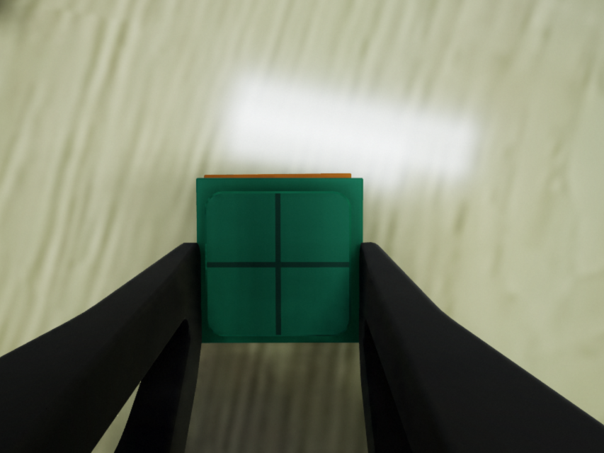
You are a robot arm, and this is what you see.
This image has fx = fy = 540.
Query: Is the green square plate near (272,253) located more distant from the camera compared to pixel (487,90)?
Result: No
Query: What's the range from the camera to pixel (335,352) in millimetres?
Result: 148 mm
Query: Range to pixel (155,422) in millimetres?
Result: 87 mm
Query: distance camera pixel (600,122)
I need it in millimetres.
Result: 142 mm
Query: Figure out whether pixel (37,209) or pixel (182,273) is nearer the camera.
Result: Pixel (182,273)
Query: Range to pixel (385,327) in millimetres?
Result: 71 mm
Query: how far apart pixel (37,209) and the green square plate near (272,253)
I need it in millimetres.
Result: 83 mm
Query: In the actual world, pixel (335,352) is how far from pixel (155,422) in millimetres?
Result: 69 mm
